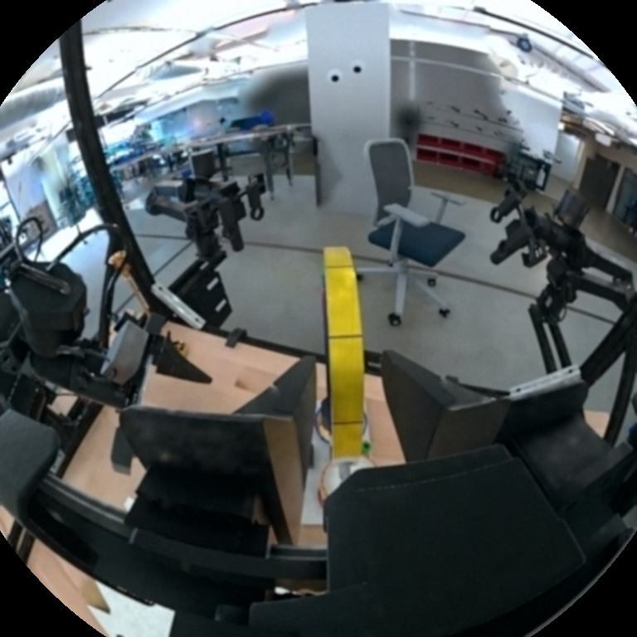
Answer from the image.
Prompt: In the camera on the hand, pixel (186, 400) is how much up or down from the gripper center line, in centimetres? Roughly is fine. Leave out the unit. Use signs: + is down.
Response: +22

Prompt: In the camera on the hand, pixel (317, 436) is how much up or down from the gripper center line, in centimetres? Roughly is fine. Leave out the unit. Count down as positive.
Response: +22

Prompt: How far is it from the fingertips to pixel (75, 318), in centimetres? Roughly is fine. Leave out the unit.
Response: 20

Prompt: Quick one: lateral offset from the jaws to pixel (186, 400), in centimetres? Roughly is fine. Leave out the unit. Positive means right.
Response: -24

Prompt: Find the distance between pixel (317, 436) and the camera. Use centimetres. Roughly is fine. Leave out the unit.
Response: 35

Prompt: How much further along its pointing direction must the tool tip go to reach the level of pixel (186, 400), in centimetres? Roughly is fine. Leave out the unit.
Response: 24

Prompt: Must the end effector translate rightward to align with pixel (317, 436)? Write 1 for yes and 0 for no.
Response: 0

